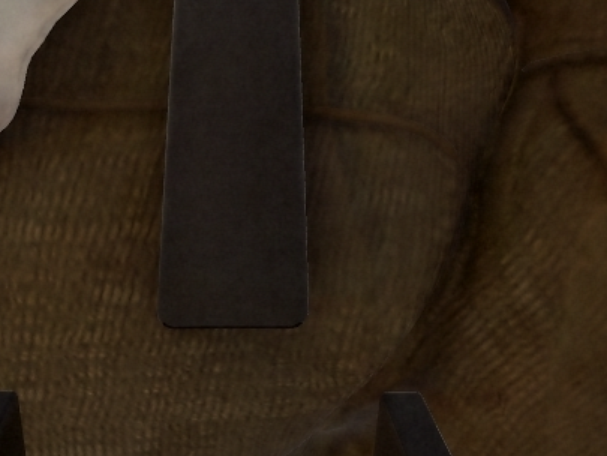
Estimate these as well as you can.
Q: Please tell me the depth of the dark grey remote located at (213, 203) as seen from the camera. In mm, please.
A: 201 millimetres
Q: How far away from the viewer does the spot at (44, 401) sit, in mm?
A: 220 millimetres
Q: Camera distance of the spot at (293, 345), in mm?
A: 232 millimetres
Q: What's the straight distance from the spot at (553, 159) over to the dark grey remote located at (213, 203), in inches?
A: 4.5 inches
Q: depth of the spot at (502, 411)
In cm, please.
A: 26.6 centimetres
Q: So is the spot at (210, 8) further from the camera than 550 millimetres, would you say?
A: No
